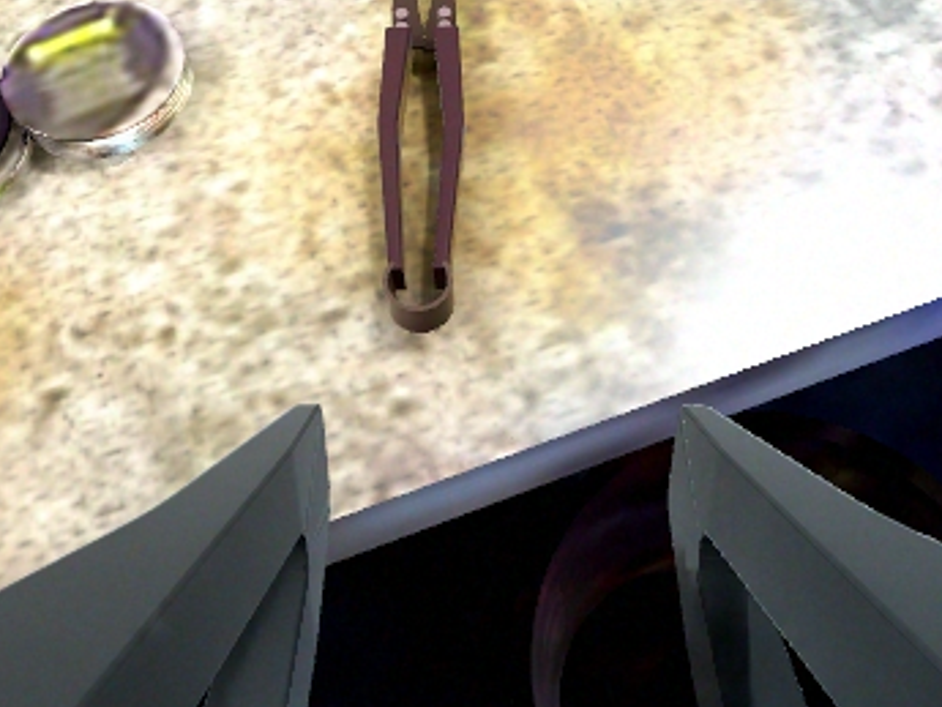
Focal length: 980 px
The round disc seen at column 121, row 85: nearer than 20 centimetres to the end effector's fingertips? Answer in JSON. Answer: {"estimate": true}
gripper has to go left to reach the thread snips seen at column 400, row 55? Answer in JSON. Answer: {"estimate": true}
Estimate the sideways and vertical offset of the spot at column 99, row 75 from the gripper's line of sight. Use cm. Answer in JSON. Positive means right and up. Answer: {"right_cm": -8.7, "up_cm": 0.3}
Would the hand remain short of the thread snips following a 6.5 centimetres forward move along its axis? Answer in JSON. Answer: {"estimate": true}
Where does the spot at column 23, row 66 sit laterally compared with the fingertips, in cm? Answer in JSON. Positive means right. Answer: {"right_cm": -10.5}
